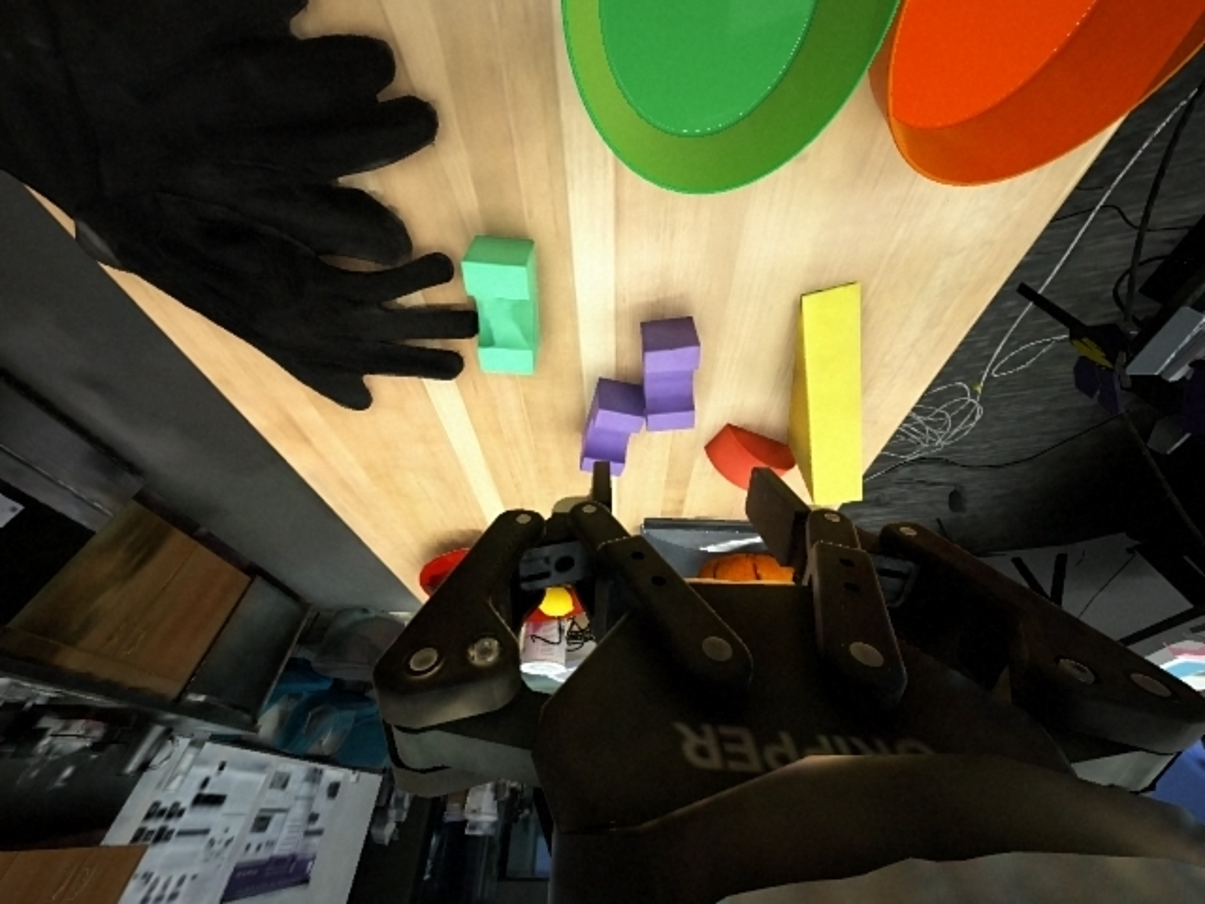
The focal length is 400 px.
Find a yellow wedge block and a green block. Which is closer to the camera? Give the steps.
Yellow wedge block: at (819, 424), depth: about 30.2 cm
Green block: at (484, 274), depth: about 22.4 cm
Depths: 22.4 < 30.2
Answer: green block
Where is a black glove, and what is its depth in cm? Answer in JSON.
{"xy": [179, 255], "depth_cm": 23.5}
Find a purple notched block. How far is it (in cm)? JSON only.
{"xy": [618, 398], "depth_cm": 31.2}
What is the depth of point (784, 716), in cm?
6.3
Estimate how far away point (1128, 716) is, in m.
0.065
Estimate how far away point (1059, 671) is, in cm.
7.0
